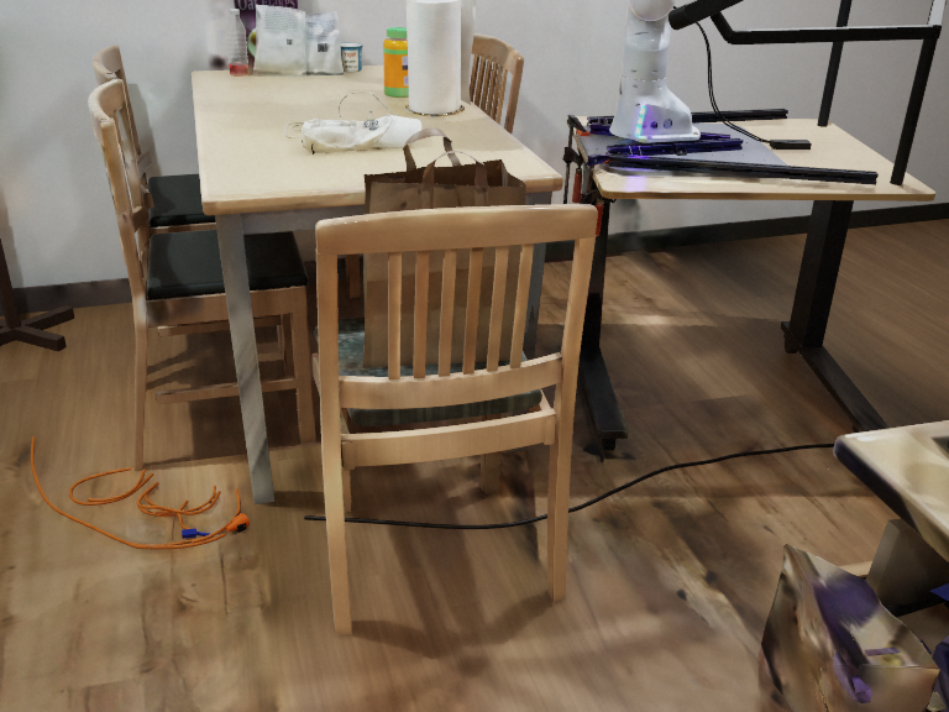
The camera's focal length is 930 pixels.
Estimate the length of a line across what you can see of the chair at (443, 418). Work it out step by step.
Physical span ≈ 47.9 cm
Endpoints: (321, 421), (574, 416)
Span in the image = √((574 − 321)² + (421 − 416)²) = 253 px
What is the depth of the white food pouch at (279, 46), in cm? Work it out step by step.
Physical span ≈ 20.4 cm
Endpoints: (279, 6), (279, 76)
Span in the image = 76 − 6 = 70 px
Depth = focal length × physical span / span in the image = 930 × 20.4 / 70 = 271.0 cm
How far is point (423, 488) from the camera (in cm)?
229.2
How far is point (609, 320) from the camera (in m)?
3.16
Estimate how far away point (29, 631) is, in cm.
184.5
